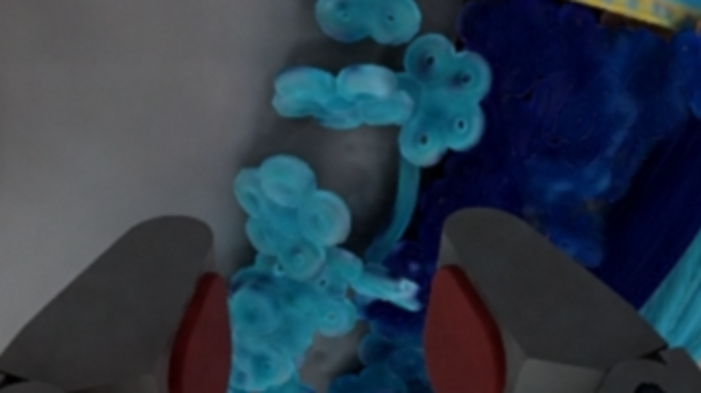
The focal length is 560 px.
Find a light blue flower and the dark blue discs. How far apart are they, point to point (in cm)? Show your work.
Light blue flower: pixel (289, 198), depth ≈ 14.3 cm
Dark blue discs: pixel (589, 121), depth ≈ 16.0 cm
Offset across the image ≈ 10.0 cm
Depth offset = 16.0 − 14.3 = 1.7 cm
Total distance = √(offset across the image² + depth offset²) = √(10.0² + 1.7²) = 10.1 cm
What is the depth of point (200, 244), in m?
0.106
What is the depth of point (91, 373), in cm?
7.7
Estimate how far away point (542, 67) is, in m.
0.156
